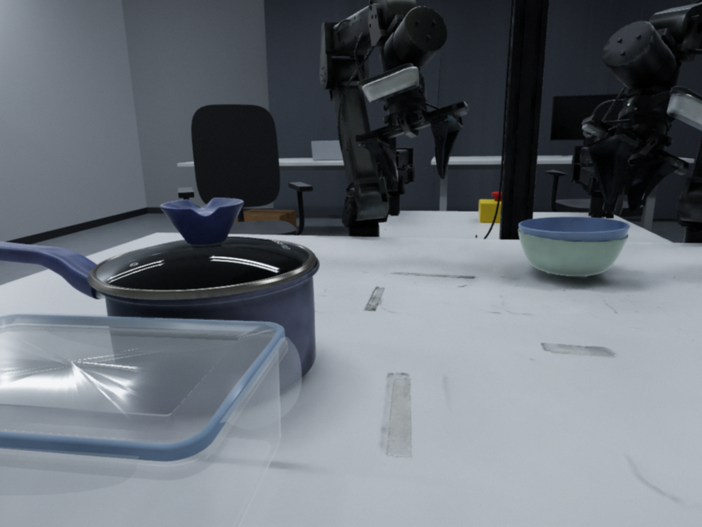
Taking 400 millimetres as the threshold, is the clear plastic container at pixel (59,423) beyond it from the camera? True or false?
=> False.
Which is closer: point (495,308), the glass pot lid at pixel (155,276)?
=> The glass pot lid at pixel (155,276).
For the blue bowl at pixel (590,224) and point (690,238), which is farther from the camera?
=> Point (690,238).
